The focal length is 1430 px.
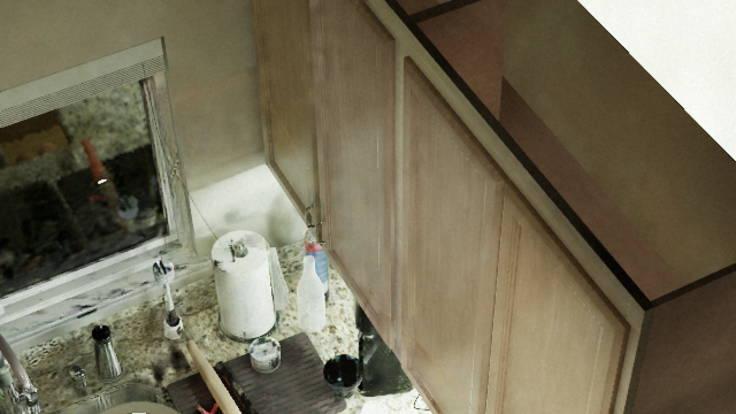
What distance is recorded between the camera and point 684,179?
251.9 cm

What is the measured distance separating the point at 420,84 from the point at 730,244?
0.616 meters

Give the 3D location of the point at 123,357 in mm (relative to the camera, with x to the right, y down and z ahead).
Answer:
(-681, 418, 3983)

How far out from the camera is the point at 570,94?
2792 millimetres

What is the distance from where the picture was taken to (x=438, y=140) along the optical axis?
2.625m

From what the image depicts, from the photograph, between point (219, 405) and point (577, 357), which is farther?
point (219, 405)

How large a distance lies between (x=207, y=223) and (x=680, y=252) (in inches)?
63.38

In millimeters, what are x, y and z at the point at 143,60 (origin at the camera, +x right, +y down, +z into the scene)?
(-531, -346, 3377)

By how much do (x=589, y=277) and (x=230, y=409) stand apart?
173.9 centimetres

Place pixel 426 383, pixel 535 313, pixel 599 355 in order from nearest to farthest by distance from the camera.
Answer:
pixel 599 355
pixel 535 313
pixel 426 383

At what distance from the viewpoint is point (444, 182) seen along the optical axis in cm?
267.4

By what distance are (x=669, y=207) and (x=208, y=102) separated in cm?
138.5

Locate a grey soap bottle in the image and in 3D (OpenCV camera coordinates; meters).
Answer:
(114, 363), at (-0.688, 0.426, 3.878)

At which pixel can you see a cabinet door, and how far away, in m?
[362, 202], 3.163 m

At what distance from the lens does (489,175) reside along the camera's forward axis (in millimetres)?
2446

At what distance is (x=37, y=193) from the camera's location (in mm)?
3614

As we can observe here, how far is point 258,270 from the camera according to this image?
381.1cm

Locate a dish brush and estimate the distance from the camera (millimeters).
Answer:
(174, 327), 3982 millimeters

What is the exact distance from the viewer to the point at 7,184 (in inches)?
139.57

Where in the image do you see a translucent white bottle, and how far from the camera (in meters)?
(311, 292), 3.907 meters

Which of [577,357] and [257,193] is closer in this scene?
[577,357]

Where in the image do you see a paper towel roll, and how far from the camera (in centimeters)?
[260, 292], 388.0 centimeters
